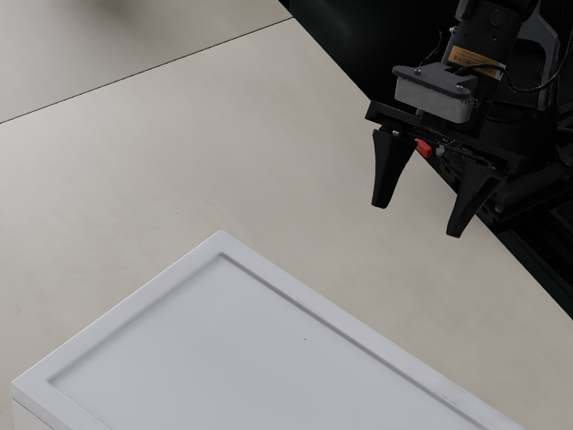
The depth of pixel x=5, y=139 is 2.26 metres.
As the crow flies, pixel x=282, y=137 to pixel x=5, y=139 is 0.30 metres.
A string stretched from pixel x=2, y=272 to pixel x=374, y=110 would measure 0.44 metres.
